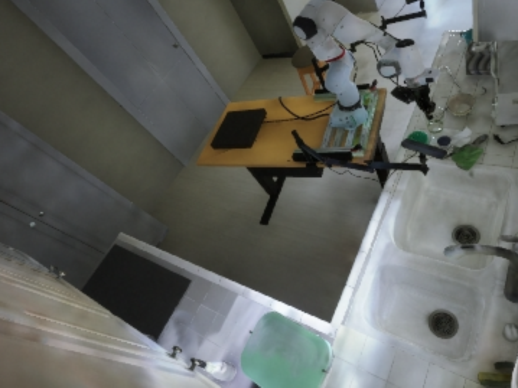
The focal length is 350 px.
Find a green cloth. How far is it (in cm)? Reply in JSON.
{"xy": [461, 157], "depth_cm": 154.1}
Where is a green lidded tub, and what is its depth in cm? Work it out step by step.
Pixel: (266, 358)
Endpoints: (248, 339), (328, 379)
Apparent size = √((328 − 248)² + (379 − 339)²) = 89 px
Physical size ≈ 31.5 cm
Distance = focal length × physical size / apparent size = 350 × 31.5 / 89 = 123.9 cm
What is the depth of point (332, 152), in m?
1.896
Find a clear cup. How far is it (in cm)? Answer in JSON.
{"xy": [437, 116], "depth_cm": 148.0}
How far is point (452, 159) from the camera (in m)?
1.555
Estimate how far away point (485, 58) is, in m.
1.687
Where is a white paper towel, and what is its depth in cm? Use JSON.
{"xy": [456, 137], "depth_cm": 156.2}
